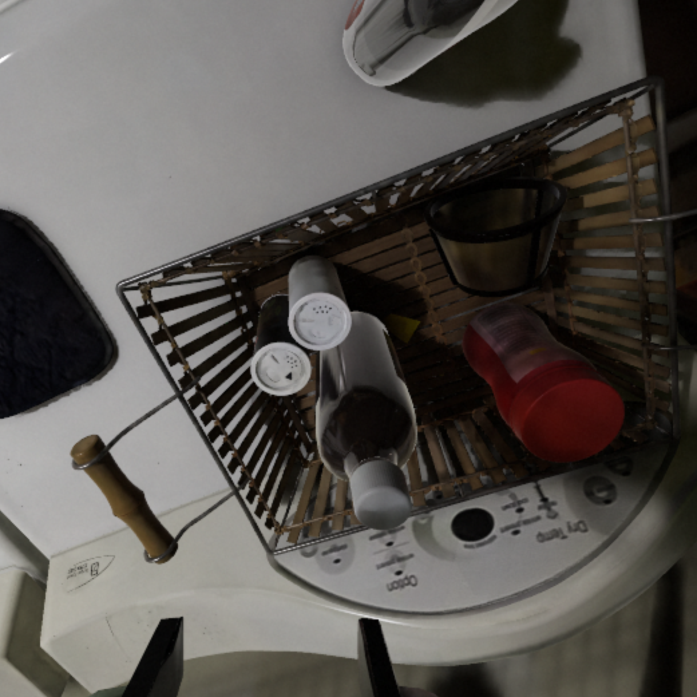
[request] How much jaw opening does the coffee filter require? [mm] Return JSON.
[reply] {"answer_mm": 76}
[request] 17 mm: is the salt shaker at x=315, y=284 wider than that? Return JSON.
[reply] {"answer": true}
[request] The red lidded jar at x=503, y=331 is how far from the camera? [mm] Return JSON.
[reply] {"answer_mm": 360}
